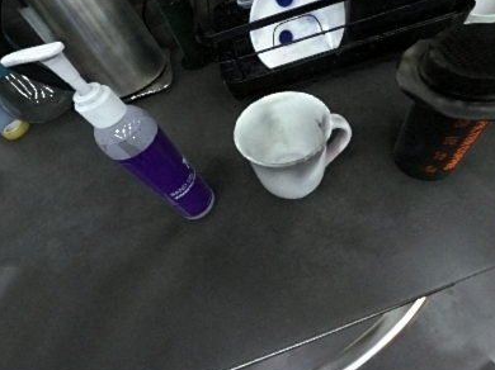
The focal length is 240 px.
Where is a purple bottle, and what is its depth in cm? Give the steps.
Position in the image: (155, 164)
Endpoints: (29, 48), (211, 207)
Apparent size = √((211 − 29)² + (207 − 48)²) = 242 px
Actual size ≈ 20.3 cm
Distance from the camera = focal length × actual size / apparent size = 240 × 20.3 / 242 = 20.1 cm
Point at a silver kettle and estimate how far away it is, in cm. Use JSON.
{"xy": [113, 52], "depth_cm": 40.0}
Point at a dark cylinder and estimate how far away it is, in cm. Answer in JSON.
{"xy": [428, 136], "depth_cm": 21.8}
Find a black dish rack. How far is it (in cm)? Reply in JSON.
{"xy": [239, 55], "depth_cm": 46.8}
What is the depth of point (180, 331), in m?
0.236
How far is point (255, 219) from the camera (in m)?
0.284
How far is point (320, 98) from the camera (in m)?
0.372
